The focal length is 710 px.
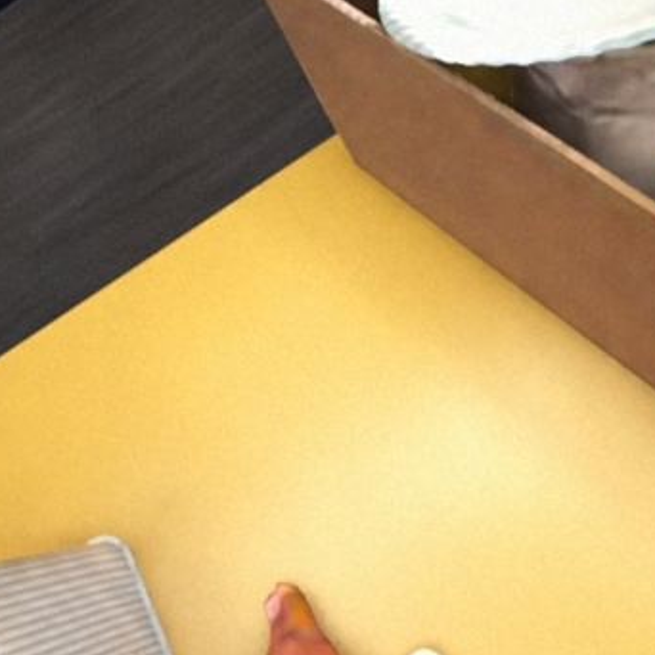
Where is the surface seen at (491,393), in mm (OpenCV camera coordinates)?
(121, 46, 527)

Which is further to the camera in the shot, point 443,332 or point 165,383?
point 165,383

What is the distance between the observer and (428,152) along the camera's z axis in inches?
16.13

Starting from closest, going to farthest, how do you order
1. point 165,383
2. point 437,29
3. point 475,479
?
point 437,29 < point 475,479 < point 165,383

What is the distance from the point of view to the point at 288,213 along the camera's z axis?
1.980ft

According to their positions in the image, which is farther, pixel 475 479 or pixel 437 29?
pixel 475 479

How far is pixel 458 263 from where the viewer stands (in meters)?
0.555

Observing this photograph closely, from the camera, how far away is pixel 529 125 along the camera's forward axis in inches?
11.11

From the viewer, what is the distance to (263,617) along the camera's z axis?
537 mm

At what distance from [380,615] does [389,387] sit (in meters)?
0.154

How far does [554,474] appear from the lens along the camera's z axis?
1.657ft

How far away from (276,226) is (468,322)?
18.3 centimetres

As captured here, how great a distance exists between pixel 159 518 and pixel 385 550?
0.583 feet

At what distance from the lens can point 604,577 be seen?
485mm

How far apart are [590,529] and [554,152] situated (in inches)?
12.08

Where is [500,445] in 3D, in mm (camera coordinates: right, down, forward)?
(124, 81, 518)

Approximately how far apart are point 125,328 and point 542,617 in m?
0.389

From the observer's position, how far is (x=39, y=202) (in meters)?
1.598

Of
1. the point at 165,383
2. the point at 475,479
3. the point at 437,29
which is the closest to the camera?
the point at 437,29

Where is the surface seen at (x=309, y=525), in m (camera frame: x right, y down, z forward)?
(-0.013, 0.141, 0.542)

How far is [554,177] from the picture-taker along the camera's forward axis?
0.990 ft

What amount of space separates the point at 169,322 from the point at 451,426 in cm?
25.0
